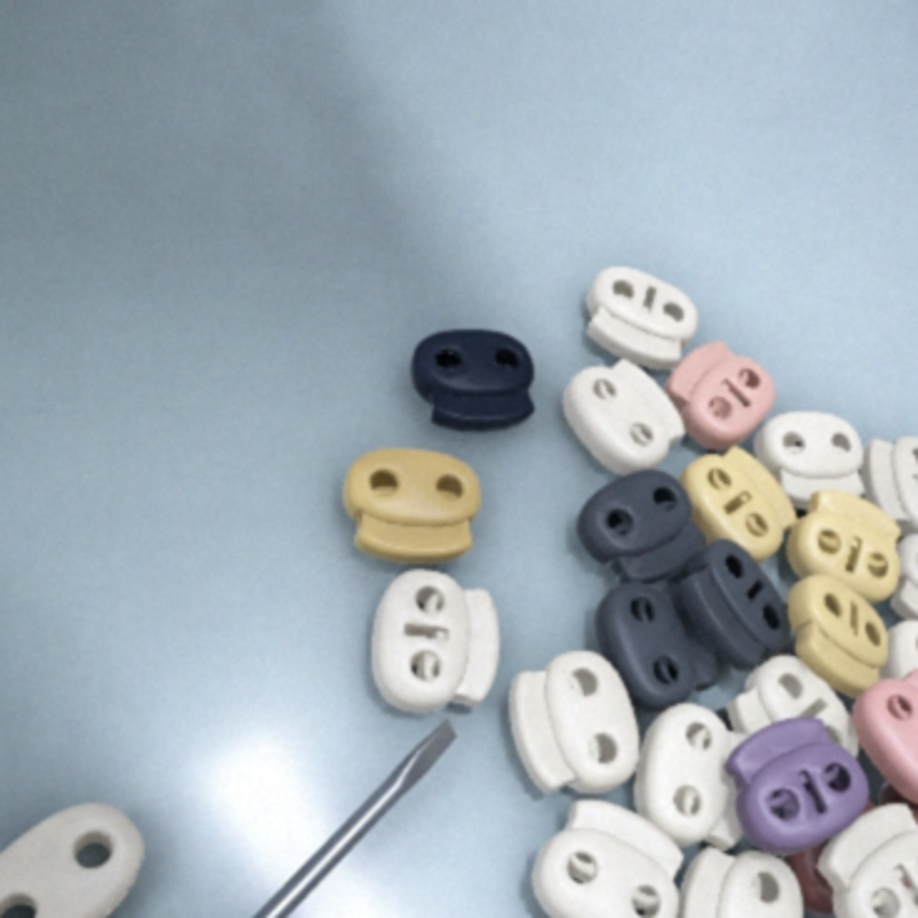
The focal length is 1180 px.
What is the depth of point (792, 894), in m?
0.159
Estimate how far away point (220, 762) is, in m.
0.147
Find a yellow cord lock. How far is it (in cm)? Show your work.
Location: (400, 520)
Edges: (344, 506), (480, 506)
Span in the image = 480 − 344 = 136 px
True span ≈ 1.9 cm
Distance = focal length × true span / span in the image = 1180 × 1.9 / 136 = 16.5 cm
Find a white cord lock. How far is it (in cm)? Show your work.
Location: (574, 699)
Edges: (552, 661), (596, 792)
Span in the image = √((596 − 552)² + (792 − 661)²) = 138 px
True span ≈ 1.9 cm
Distance = focal length × true span / span in the image = 1180 × 1.9 / 138 = 16.2 cm
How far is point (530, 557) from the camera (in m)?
0.177
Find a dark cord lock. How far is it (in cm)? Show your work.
Location: (669, 530)
Edges: (601, 486), (683, 568)
Span in the image = √((683 − 601)² + (568 − 486)²) = 116 px
True span ≈ 1.8 cm
Distance = focal length × true span / span in the image = 1180 × 1.8 / 116 = 18.3 cm
